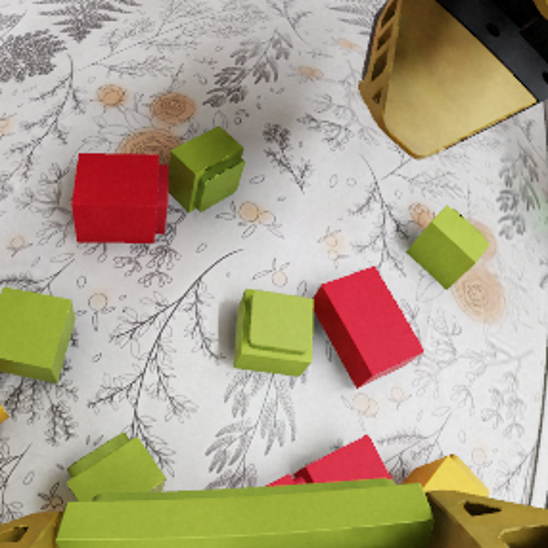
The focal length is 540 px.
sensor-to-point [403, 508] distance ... 0.082 m
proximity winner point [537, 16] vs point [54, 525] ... point [54, 525]
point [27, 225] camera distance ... 0.254 m
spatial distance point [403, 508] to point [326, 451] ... 0.155 m
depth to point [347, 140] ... 0.336 m
